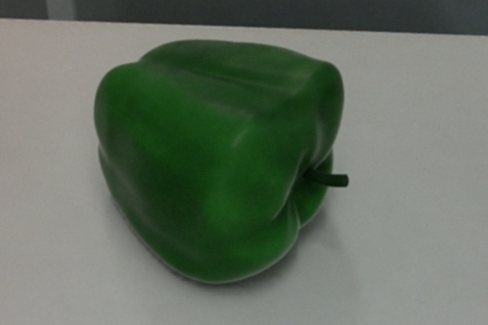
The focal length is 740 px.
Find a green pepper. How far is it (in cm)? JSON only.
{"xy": [175, 113], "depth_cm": 24.2}
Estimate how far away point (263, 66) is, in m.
0.26
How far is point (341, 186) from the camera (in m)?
0.26
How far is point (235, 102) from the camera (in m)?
0.24
